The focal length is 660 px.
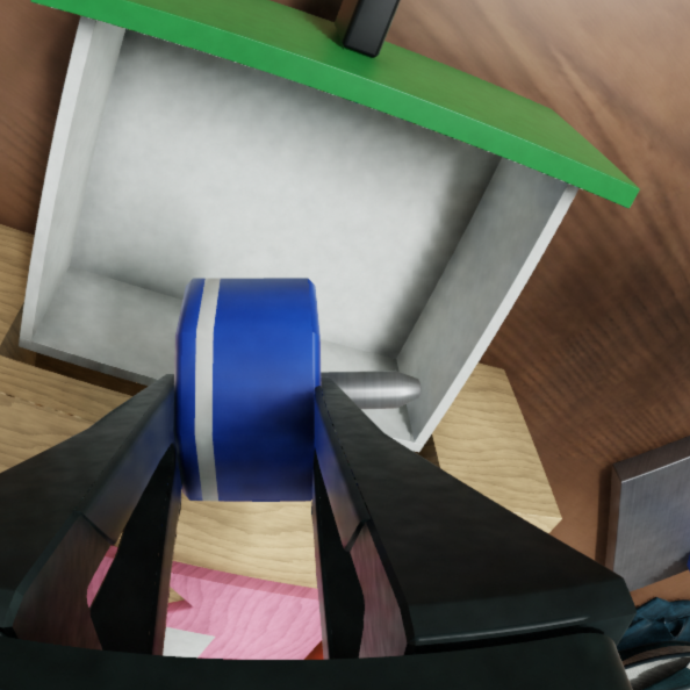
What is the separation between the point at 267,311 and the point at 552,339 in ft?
0.590

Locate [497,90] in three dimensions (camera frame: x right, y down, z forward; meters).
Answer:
(0.048, -0.077, 0.190)

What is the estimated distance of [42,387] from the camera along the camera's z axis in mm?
170

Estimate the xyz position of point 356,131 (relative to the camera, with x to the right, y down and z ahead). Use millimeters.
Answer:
(4, -65, 195)

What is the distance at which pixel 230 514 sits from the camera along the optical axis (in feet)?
0.643

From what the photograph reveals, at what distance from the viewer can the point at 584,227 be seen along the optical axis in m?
0.238

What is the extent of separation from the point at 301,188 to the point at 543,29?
0.313 ft

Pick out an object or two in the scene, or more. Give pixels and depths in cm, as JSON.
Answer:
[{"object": "blue cylinder", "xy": [257, 407], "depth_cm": 11.5}]

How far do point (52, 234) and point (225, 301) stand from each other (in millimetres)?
73

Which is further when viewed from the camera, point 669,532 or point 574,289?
point 669,532

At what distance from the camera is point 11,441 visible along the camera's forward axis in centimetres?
17.3

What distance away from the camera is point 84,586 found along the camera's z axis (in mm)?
66

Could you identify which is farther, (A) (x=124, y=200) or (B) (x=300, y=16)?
(A) (x=124, y=200)

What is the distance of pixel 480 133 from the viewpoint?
0.463 feet

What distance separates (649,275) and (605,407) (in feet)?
0.236

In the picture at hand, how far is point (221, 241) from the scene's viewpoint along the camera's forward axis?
0.215m

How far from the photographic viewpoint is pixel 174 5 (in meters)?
0.127

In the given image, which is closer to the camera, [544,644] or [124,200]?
[544,644]
